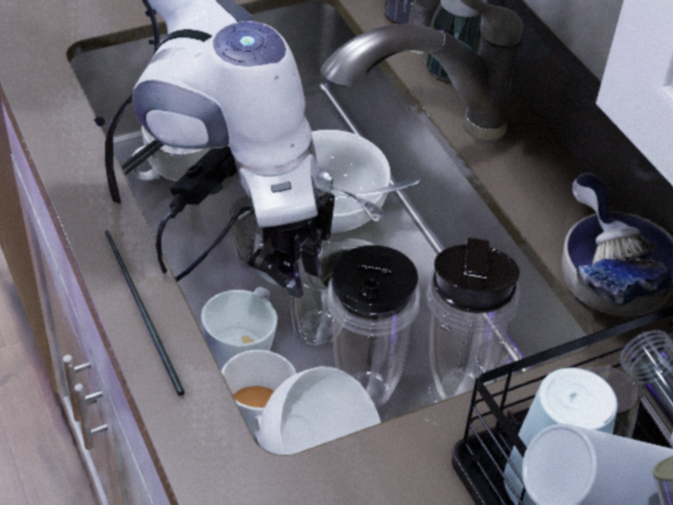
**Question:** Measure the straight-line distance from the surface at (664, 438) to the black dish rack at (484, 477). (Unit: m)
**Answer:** 0.19 m

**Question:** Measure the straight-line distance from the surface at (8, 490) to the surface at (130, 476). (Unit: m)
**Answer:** 0.71 m

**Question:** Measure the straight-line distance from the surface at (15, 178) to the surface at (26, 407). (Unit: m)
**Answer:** 0.67 m

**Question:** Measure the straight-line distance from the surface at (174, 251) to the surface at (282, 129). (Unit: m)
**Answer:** 0.45 m

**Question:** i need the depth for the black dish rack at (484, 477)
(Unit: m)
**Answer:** 1.13 m

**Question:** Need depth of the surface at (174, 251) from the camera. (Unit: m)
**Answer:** 1.58 m

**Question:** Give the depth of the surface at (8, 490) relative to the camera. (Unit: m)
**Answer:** 2.15 m

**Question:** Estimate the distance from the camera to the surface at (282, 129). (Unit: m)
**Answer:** 1.18 m

